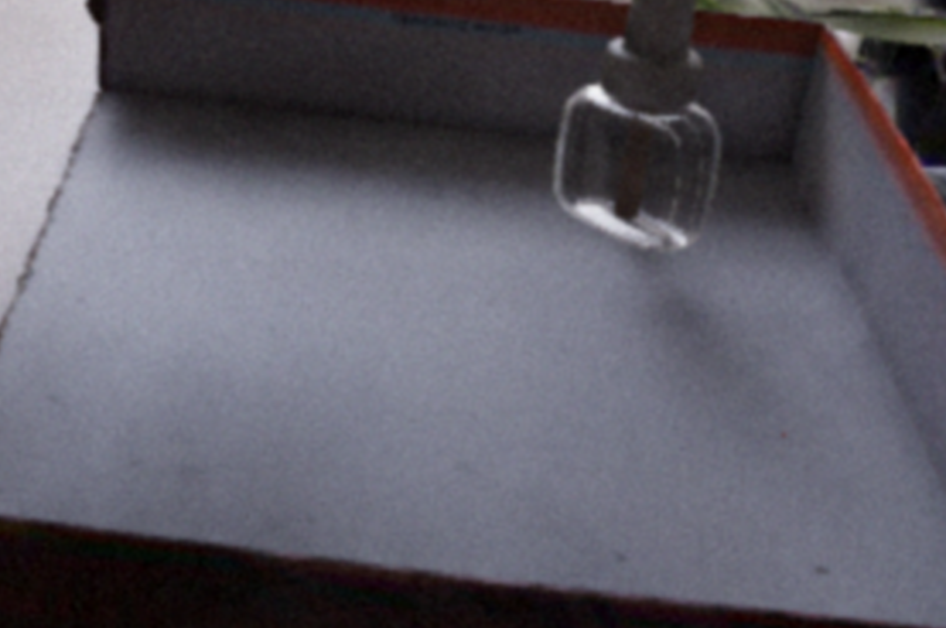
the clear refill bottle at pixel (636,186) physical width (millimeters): 46
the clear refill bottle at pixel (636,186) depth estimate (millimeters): 572
